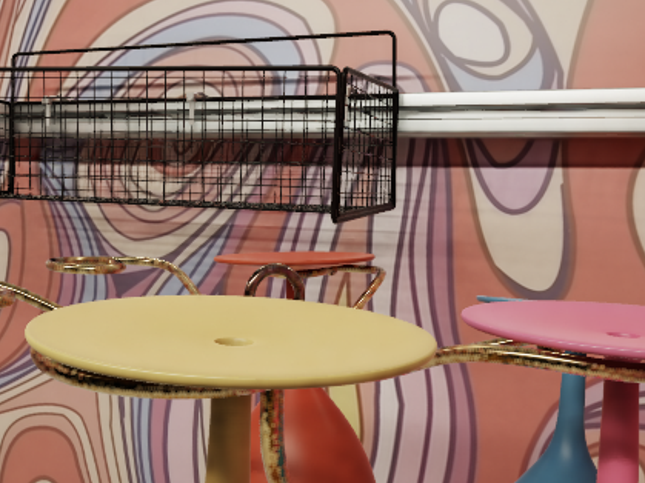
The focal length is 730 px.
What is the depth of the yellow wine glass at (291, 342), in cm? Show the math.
Physical size ~ 7.0 cm
Endpoints: (28, 342), (437, 342)
Apparent size = 437 - 28 = 409 px
Distance = focal length * physical size / apparent size = 730 * 7.0 / 409 = 12.5 cm
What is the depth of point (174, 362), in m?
0.11
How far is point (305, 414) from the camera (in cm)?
32.5
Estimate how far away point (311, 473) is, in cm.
31.2
